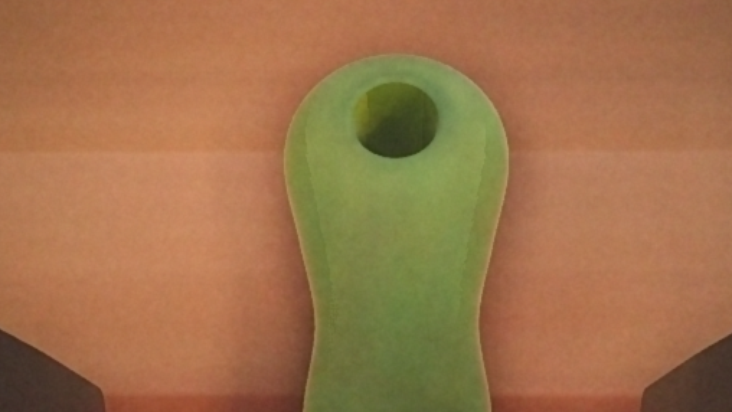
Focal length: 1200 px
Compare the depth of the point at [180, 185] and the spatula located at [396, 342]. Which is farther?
the point at [180, 185]
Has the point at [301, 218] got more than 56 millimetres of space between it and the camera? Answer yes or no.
yes
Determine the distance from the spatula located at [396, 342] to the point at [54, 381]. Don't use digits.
thirty-five millimetres
